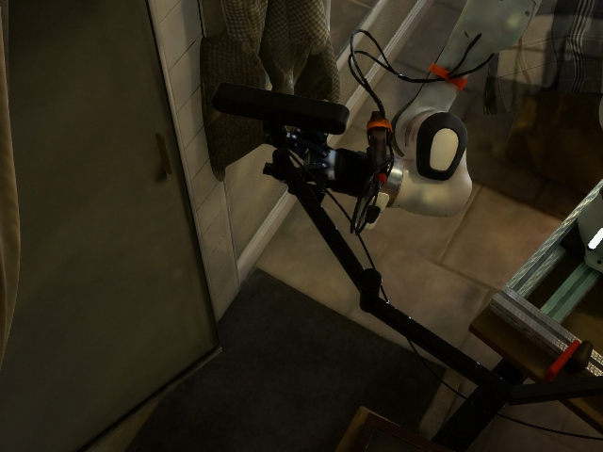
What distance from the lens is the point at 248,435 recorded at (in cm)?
204.4

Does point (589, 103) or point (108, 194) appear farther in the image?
point (589, 103)

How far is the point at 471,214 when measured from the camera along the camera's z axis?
2390mm

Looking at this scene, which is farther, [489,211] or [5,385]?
[489,211]

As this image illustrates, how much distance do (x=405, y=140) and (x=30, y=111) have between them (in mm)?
629

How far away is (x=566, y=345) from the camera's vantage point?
135.3 centimetres

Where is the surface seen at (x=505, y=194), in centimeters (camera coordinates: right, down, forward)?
(59.8, -9.2, 242.5)

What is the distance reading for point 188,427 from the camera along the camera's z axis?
205.5cm

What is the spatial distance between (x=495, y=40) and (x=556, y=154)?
1075 mm

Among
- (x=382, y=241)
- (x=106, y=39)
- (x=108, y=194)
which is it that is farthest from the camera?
(x=382, y=241)

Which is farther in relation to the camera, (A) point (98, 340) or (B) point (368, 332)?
(B) point (368, 332)

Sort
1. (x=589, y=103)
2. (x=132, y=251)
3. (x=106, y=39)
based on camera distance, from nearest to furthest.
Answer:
(x=106, y=39) → (x=132, y=251) → (x=589, y=103)

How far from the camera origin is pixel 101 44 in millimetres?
1036

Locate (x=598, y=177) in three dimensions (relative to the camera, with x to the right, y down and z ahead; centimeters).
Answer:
(83.2, -13.6, 231.6)

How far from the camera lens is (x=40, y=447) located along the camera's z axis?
168.6 centimetres

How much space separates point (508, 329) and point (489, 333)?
0.112 ft

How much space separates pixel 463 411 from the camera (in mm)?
1987

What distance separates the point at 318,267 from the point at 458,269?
0.39 meters

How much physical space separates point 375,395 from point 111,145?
115.9 cm

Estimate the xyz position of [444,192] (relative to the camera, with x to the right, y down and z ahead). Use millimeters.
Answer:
(236, -55, 1367)

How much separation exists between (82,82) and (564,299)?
0.87m

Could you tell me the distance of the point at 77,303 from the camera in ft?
4.62

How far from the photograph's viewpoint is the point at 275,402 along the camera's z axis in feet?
6.85
